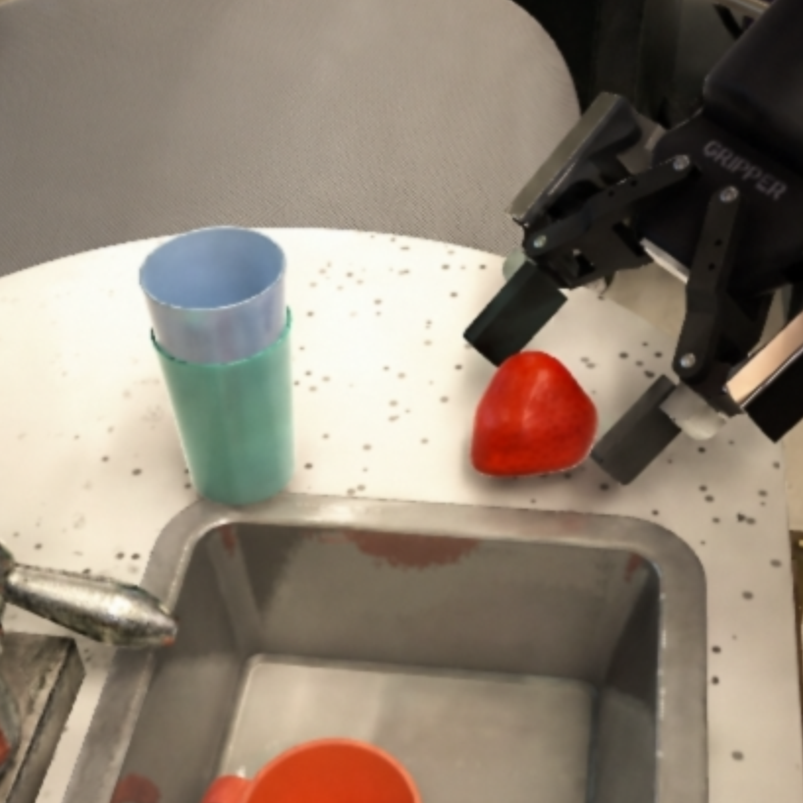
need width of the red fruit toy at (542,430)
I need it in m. Around 0.043 m across.
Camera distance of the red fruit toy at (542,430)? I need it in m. Roughly 0.490 m.
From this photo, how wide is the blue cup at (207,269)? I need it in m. 0.046 m
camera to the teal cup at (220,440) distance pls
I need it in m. About 0.486 m from the camera.
